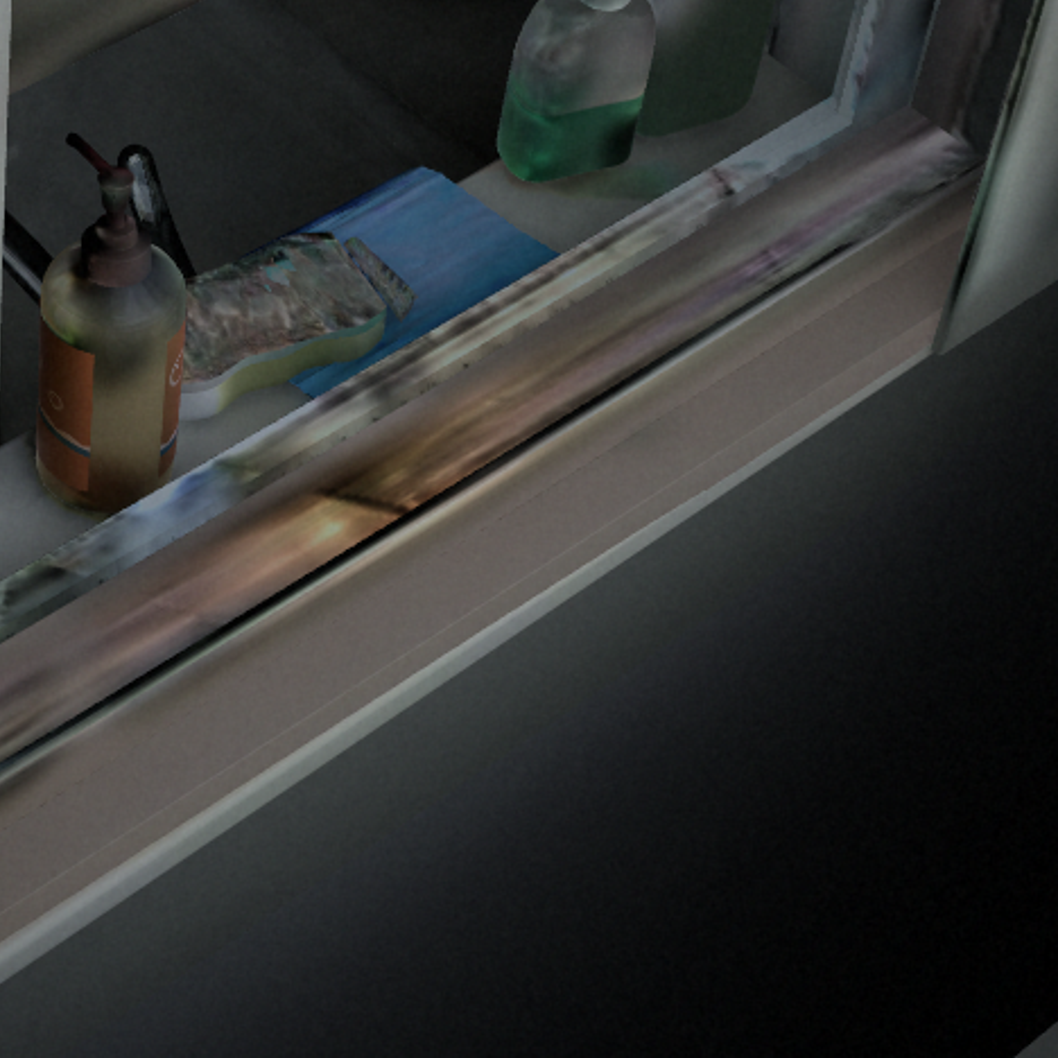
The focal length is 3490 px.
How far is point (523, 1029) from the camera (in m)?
1.974
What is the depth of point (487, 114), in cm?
217.0
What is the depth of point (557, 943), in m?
1.931
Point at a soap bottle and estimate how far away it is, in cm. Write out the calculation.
Position in the image: (87, 333)
Edges: (38, 373), (180, 382)
Size in the image = sqrt((180 - 38)**2 + (382 - 373)**2) = 142 px
Physical size ~ 6.2 cm
Distance from the camera = focal length * physical size / size in the image = 3490 * 6.2 / 142 = 152.4 cm
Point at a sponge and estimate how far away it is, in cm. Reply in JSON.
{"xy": [326, 306], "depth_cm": 163.2}
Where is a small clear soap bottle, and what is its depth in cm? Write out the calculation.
Position in the image: (602, 80)
Edges: (511, 70), (644, 96)
Size in the image = sqrt((644 - 511)**2 + (96 - 70)**2) = 136 px
Physical size ~ 6.8 cm
Distance from the camera = focal length * physical size / size in the image = 3490 * 6.8 / 136 = 174.5 cm
